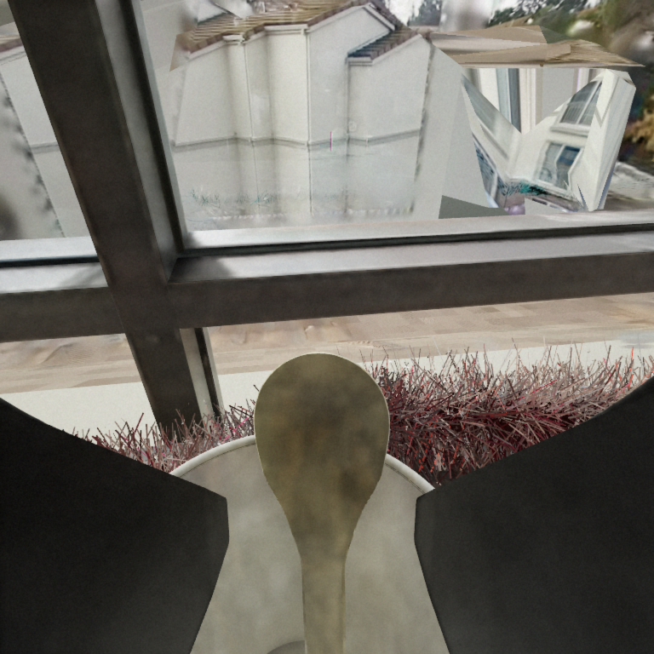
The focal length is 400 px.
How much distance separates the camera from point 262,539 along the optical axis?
0.13 m

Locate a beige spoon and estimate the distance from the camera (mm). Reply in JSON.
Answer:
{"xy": [323, 394], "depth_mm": 107}

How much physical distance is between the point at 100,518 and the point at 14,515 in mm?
12

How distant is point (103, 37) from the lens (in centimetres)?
22.3

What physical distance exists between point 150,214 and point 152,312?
8.1 cm

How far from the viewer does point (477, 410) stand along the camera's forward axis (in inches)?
9.20

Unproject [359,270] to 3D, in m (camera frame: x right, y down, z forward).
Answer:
(0.027, -0.047, 0.330)

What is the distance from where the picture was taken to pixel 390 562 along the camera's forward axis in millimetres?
118

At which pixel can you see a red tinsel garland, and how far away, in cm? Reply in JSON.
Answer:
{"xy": [438, 424], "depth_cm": 22.9}

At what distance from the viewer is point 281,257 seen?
351 mm

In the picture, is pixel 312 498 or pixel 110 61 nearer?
pixel 312 498

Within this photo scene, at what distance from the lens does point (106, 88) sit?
23.6cm

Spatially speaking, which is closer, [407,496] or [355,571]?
[407,496]

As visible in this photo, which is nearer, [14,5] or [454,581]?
[454,581]

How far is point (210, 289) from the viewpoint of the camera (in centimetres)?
32.0

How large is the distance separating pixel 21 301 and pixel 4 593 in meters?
0.34

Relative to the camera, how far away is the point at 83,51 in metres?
0.23

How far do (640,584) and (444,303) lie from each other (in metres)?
0.34

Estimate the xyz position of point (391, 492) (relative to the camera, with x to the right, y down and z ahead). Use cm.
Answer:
(1.7, 4.5, 10.8)
